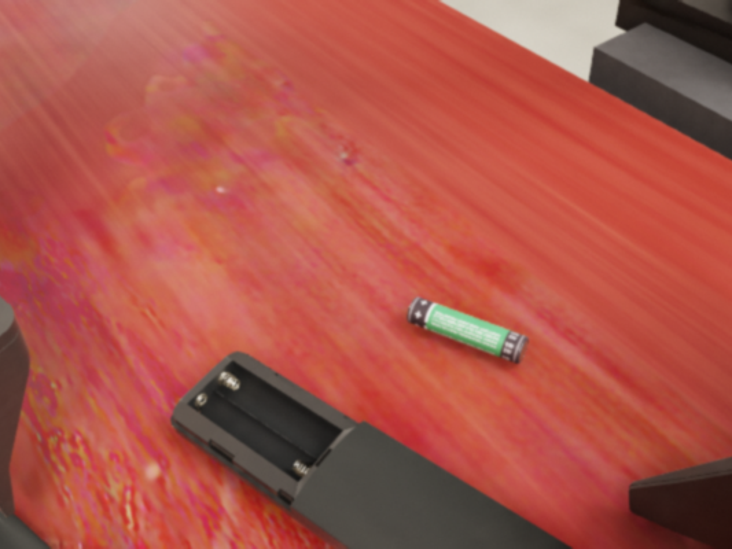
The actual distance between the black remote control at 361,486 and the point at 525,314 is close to 96 mm.
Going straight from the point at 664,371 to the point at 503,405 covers 57 mm.
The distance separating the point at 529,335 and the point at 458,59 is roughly 188 mm.
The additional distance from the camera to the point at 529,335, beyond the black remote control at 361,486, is 52 mm.
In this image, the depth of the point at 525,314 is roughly 283 mm.
